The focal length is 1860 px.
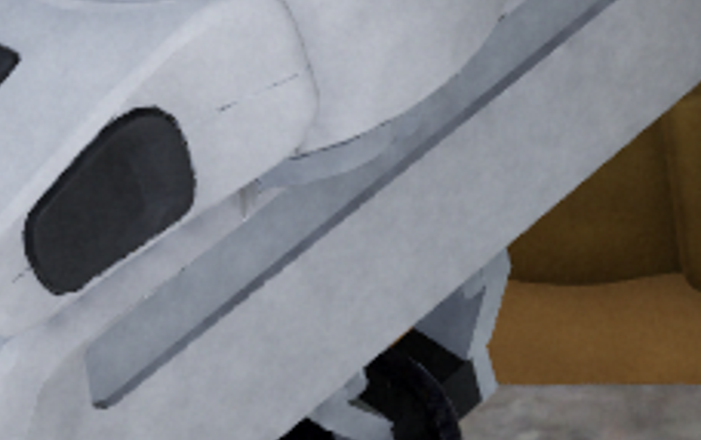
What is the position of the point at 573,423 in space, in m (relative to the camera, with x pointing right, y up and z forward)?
(0.063, -0.057, 0.525)

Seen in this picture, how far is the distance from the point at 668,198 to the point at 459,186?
0.34 meters

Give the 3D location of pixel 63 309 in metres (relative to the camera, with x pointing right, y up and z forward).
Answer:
(-0.046, -0.014, 0.297)

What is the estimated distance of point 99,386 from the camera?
1.090 feet

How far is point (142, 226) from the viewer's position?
299mm

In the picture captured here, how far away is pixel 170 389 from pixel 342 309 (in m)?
0.04

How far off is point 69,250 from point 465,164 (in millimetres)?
105

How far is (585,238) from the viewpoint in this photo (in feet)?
2.33

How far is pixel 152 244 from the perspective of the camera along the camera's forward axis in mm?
304

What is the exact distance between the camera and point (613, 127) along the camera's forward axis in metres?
0.40

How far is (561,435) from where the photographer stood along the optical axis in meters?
0.52

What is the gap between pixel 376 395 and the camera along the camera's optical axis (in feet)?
1.35

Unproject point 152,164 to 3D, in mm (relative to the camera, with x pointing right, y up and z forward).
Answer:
(-31, 9, 294)

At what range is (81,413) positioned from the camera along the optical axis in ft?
1.08

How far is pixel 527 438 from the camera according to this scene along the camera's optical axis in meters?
0.53
